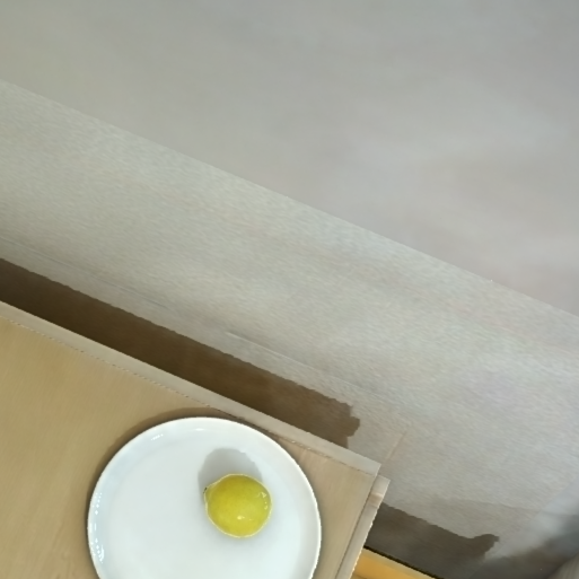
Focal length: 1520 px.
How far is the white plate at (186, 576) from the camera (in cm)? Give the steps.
Real size ≈ 26.5 cm
Opposite edges: (88, 531), (320, 531)
Size in the image = 320 - 88 = 232 px
Distance from the camera = focal length × real size / size in the image = 1520 × 26.5 / 232 = 173.6 cm
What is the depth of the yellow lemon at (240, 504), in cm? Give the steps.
Real size ≈ 7.3 cm
Opposite edges: (210, 520), (268, 491)
Size in the image = √((268 - 210)² + (520 - 491)²) = 65 px
Distance from the camera = focal length × real size / size in the image = 1520 × 7.3 / 65 = 170.7 cm
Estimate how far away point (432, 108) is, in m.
1.287
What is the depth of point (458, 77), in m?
1.234
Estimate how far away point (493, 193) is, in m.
1.365
